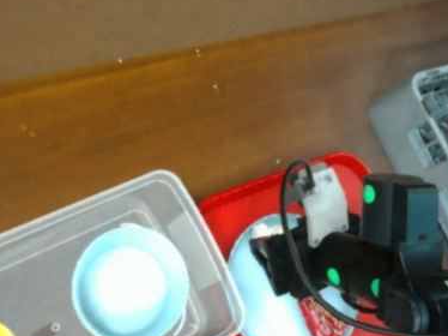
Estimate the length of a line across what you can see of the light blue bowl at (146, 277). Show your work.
True span: about 11.9 cm
Opposite edges: (73, 286), (189, 286)
Apparent span = 189 - 73 = 116 px
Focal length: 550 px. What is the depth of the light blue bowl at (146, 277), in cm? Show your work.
Distance from the camera = focal length * true span / apparent span = 550 * 11.9 / 116 = 56.4 cm
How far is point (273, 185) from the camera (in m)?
0.745
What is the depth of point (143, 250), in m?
0.619
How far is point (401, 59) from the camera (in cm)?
96.0
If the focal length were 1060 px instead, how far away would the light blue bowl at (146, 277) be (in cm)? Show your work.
Distance from the camera = focal length * true span / apparent span = 1060 * 11.9 / 116 = 108.7 cm
